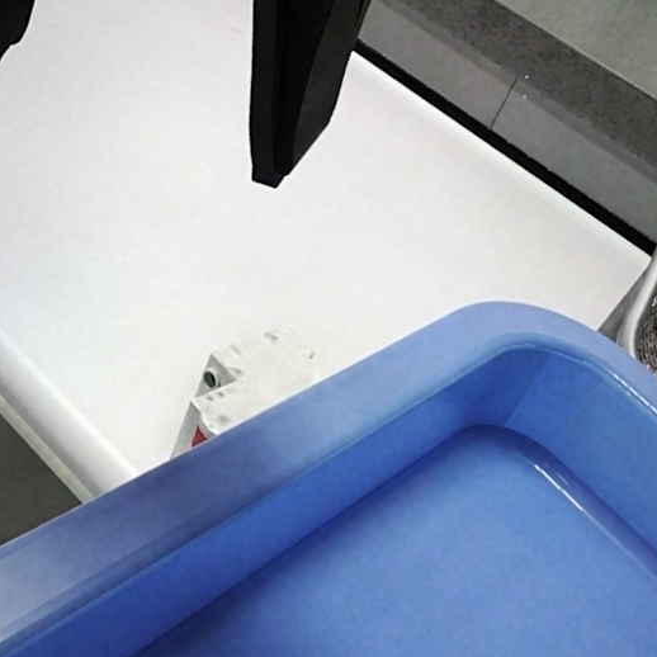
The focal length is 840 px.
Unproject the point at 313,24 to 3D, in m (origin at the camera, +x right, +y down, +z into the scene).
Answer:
(-0.002, -0.041, 0.116)

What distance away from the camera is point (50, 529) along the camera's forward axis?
12.2 cm

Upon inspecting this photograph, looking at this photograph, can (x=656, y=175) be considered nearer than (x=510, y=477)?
No

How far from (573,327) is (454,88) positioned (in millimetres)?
534

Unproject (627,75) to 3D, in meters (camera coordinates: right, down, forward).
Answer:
(0.214, -0.180, 0.616)

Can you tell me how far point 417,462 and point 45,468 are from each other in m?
1.121

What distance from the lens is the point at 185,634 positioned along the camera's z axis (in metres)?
0.148

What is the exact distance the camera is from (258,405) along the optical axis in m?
0.293

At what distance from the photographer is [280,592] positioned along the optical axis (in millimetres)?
162

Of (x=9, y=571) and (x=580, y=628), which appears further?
(x=580, y=628)

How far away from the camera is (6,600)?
0.366ft

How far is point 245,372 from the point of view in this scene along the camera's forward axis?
0.304 meters

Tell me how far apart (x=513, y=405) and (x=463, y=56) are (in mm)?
542

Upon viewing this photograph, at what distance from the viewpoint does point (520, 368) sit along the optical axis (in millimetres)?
205

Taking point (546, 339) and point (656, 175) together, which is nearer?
point (546, 339)

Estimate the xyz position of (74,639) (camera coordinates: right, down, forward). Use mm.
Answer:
(-37, 45, 118)

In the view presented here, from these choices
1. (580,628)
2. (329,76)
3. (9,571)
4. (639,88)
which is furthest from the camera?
(639,88)

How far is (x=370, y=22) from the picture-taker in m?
0.741

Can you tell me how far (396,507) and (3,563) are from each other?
0.096 metres

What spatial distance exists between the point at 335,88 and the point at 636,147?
526mm

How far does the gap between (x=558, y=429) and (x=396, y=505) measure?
0.169 feet

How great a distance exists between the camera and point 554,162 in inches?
26.35

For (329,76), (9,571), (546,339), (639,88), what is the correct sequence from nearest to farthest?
(9,571), (329,76), (546,339), (639,88)
